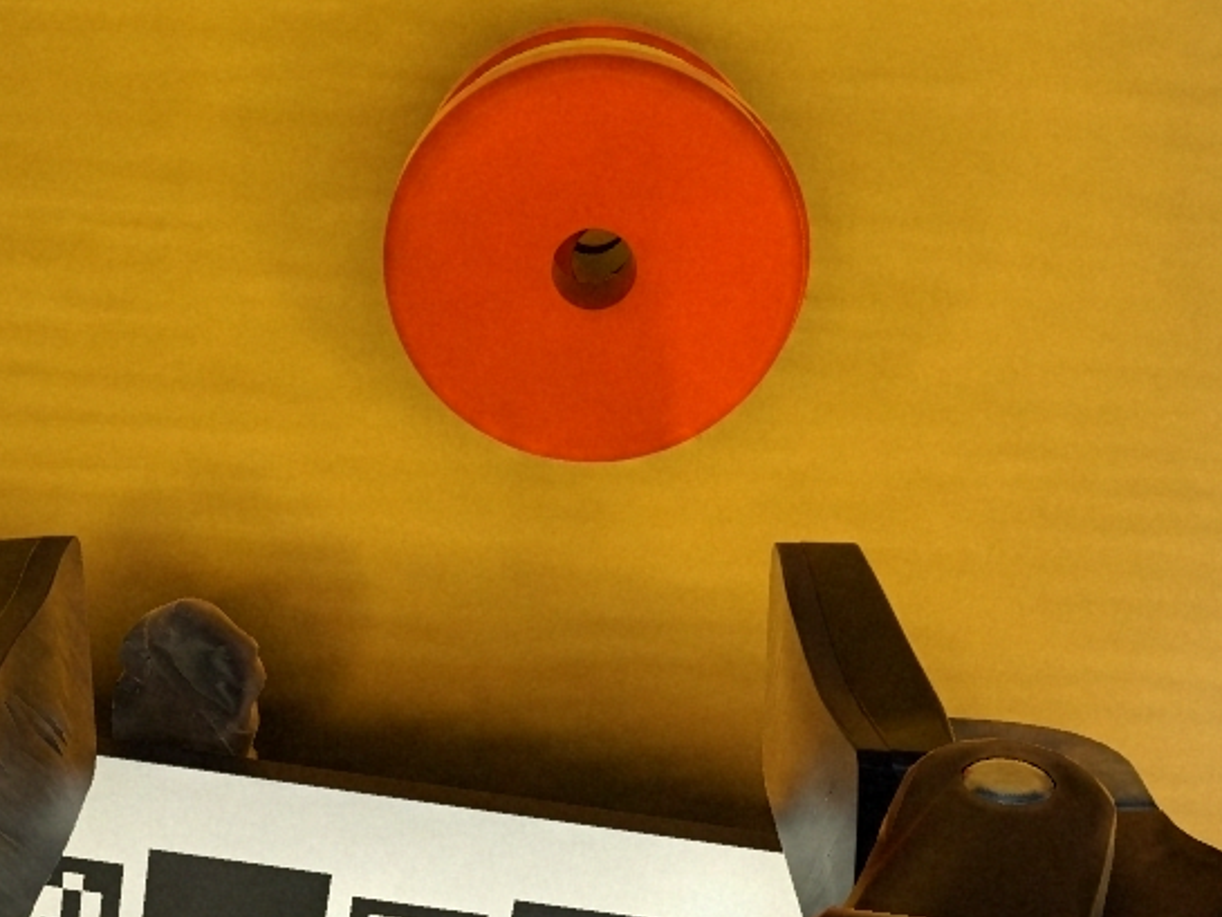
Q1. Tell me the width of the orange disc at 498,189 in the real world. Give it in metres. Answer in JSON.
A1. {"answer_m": 0.038}

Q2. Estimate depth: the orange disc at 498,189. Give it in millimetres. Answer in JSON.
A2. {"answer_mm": 166}

